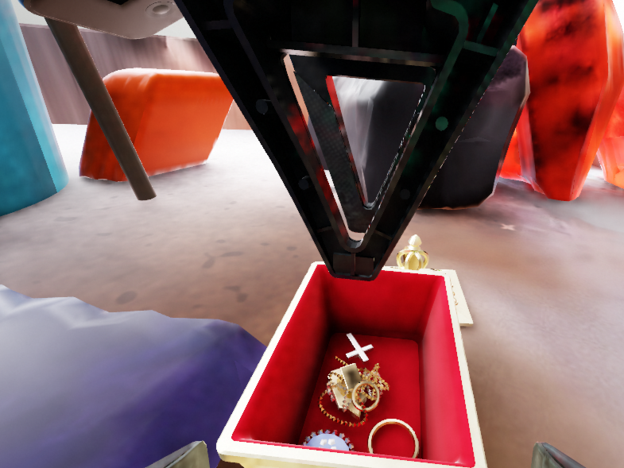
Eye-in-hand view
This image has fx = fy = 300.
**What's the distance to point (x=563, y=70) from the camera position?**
354 millimeters.

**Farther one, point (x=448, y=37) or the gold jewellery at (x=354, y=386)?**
The gold jewellery at (x=354, y=386).

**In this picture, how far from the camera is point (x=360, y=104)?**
426 millimeters.

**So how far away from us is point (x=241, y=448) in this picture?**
77 millimeters.

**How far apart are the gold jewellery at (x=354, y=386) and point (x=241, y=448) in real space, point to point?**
52 millimeters.

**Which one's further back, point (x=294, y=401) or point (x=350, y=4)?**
Point (x=294, y=401).

